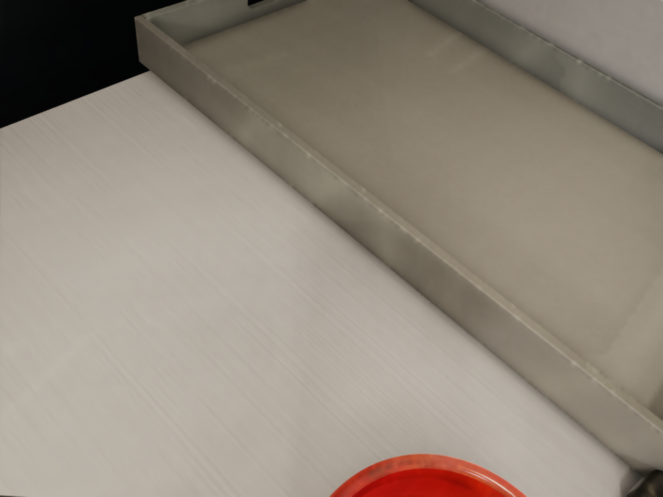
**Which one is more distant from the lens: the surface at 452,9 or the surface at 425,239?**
surface at 452,9

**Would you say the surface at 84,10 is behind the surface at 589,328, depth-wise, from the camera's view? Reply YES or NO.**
YES

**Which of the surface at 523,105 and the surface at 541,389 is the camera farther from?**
surface at 523,105

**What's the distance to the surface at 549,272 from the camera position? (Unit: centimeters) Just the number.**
35

